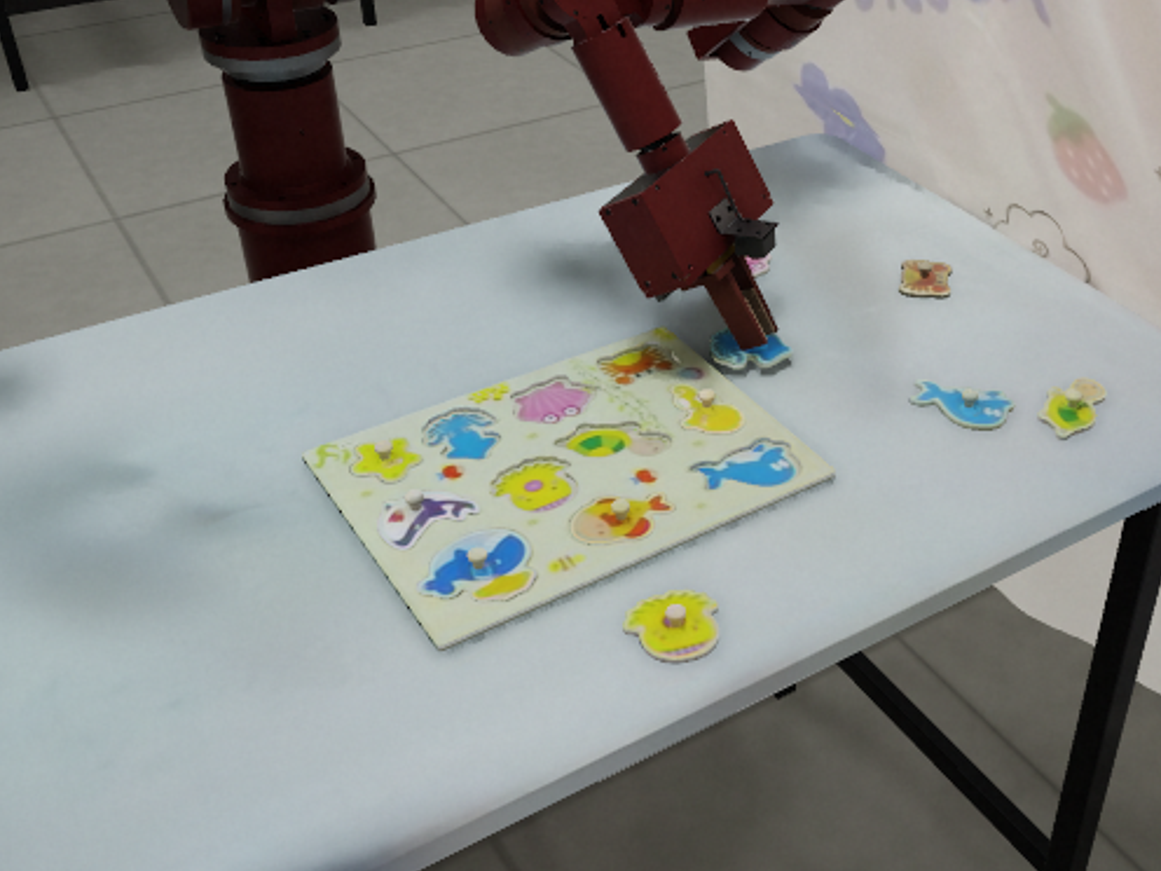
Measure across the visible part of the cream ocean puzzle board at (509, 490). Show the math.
Real span: about 29.4 cm
Edge pixels: (369, 553), (739, 389)
Span in the image = sqrt((739 - 369)^2 + (553 - 389)^2) = 405 px
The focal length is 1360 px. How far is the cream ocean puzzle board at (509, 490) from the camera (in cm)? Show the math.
Distance = focal length * real span / span in the image = 1360 * 29.4 / 405 = 98.7 cm
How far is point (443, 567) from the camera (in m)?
0.844
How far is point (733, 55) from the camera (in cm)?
122.7
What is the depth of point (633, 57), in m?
0.954
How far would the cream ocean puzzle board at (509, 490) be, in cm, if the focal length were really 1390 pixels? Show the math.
Distance = focal length * real span / span in the image = 1390 * 29.4 / 405 = 100.9 cm
